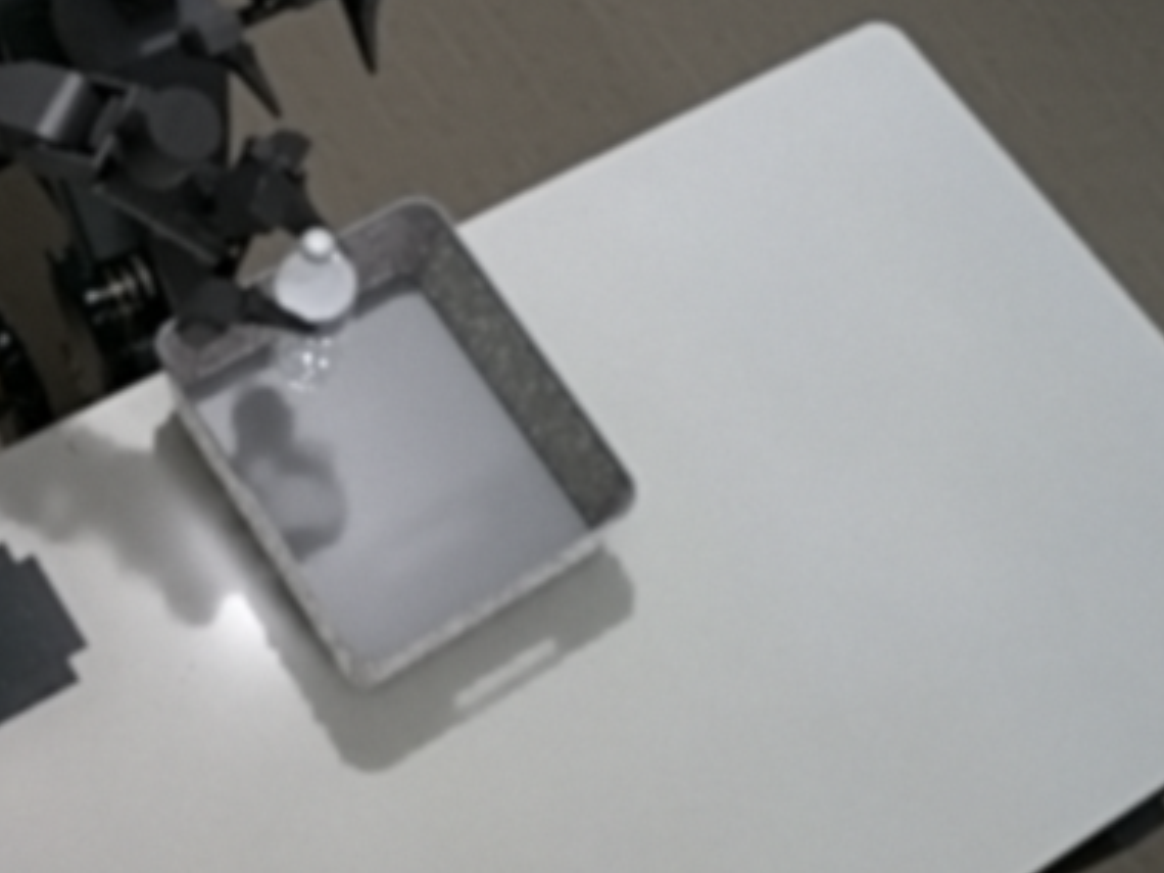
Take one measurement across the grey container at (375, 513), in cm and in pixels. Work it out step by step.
True size ≈ 29.8 cm
Edge pixels: (248, 522), (535, 338)
Apparent size = √((535 − 248)² + (522 − 338)²) = 341 px
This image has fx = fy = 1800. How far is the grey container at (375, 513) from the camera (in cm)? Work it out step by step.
Depth = focal length × true size / apparent size = 1800 × 29.8 / 341 = 157.3 cm
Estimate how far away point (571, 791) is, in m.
1.518
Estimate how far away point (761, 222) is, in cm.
178.2
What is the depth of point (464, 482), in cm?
163.7
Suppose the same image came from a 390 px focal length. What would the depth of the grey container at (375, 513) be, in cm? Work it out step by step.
Depth = focal length × true size / apparent size = 390 × 29.8 / 341 = 34.1 cm
